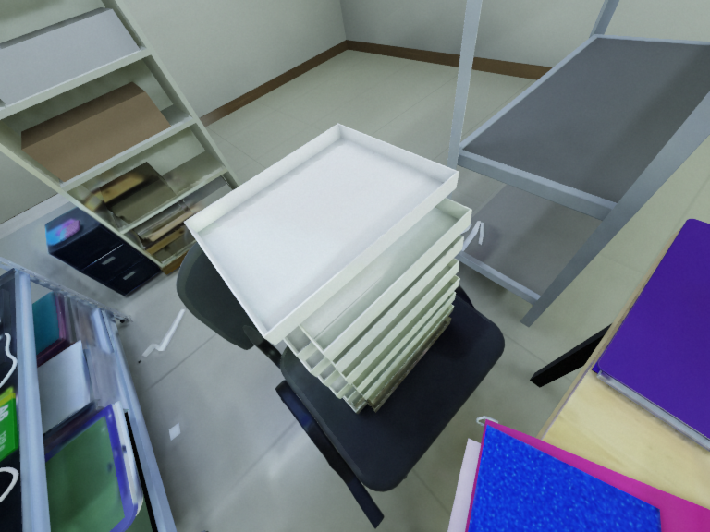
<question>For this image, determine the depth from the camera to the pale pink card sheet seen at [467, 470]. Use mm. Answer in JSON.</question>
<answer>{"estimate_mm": 291}</answer>
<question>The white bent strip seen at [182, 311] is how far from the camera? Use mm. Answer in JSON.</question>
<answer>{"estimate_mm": 1394}</answer>
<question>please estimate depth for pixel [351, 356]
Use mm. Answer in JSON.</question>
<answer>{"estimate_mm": 325}</answer>
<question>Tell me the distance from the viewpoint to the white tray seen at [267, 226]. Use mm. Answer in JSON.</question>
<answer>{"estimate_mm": 383}</answer>
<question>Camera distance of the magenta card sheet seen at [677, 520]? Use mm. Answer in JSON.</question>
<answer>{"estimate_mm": 244}</answer>
